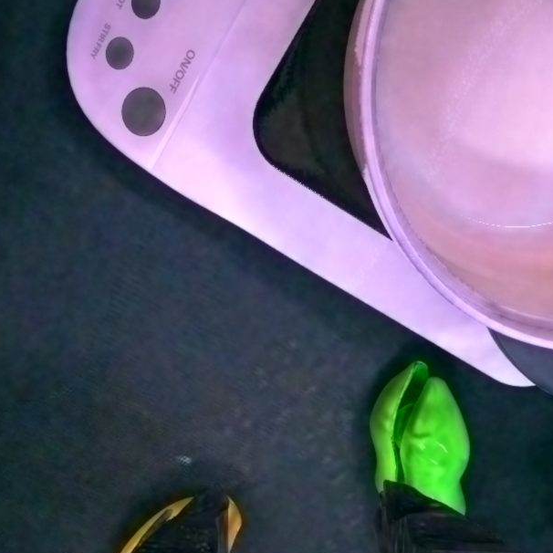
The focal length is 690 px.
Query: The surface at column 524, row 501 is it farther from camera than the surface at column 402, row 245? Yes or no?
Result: yes
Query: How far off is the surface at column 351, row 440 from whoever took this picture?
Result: 26.3 cm
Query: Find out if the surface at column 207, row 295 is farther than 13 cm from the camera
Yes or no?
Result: yes
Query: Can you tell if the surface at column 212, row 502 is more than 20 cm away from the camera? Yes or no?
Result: no
